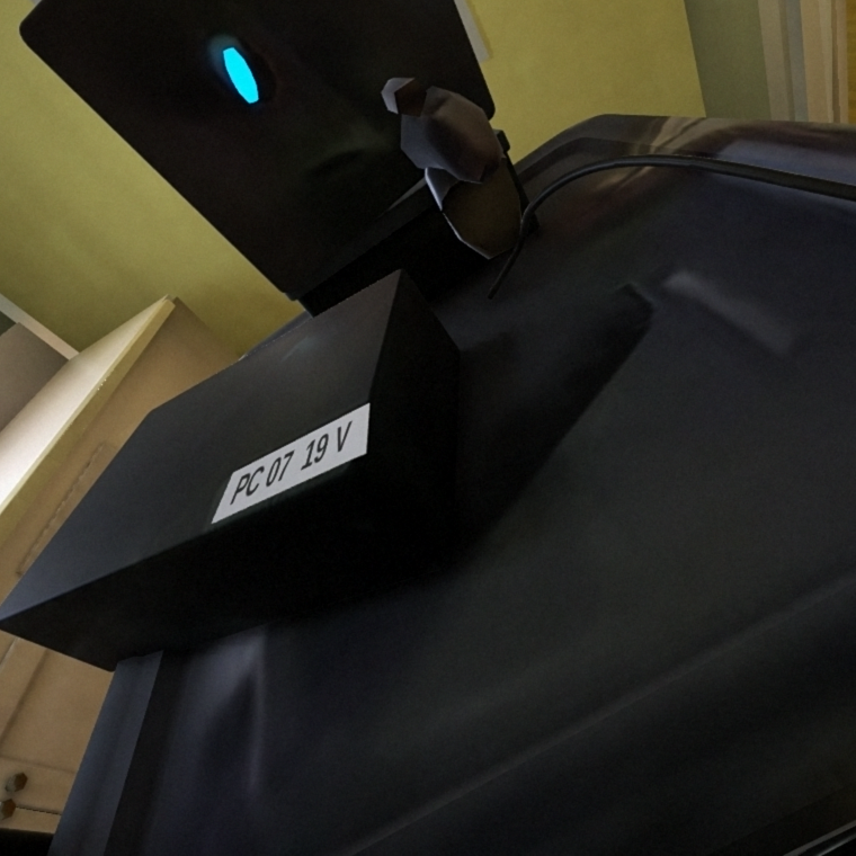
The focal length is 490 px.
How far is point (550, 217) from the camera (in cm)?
37.0
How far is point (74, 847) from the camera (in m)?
0.177
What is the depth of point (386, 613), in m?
0.189
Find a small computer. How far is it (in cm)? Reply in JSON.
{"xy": [347, 470], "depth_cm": 15.2}
